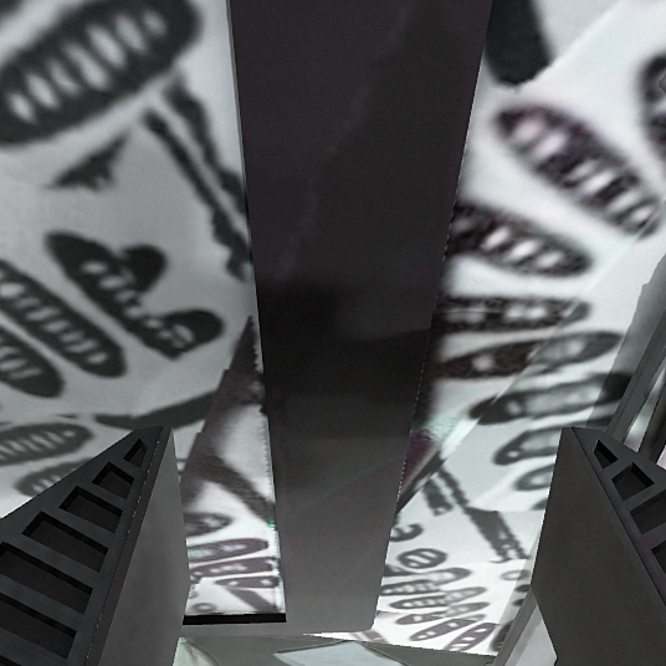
Camera distance of the black screen bezel at [377, 97]? Tell me briefly. Answer: Looking through the camera, the black screen bezel at [377, 97] is about 8.4 cm away.
Tell me how far into the scene the surface at [457, 37] sits, measured from the camera. Tell me briefly. Answer: The depth of the surface at [457, 37] is 7.9 cm.
Distance from camera to the surface at [285, 278]: does it exceed 5.2 cm? Yes or no? Answer: yes
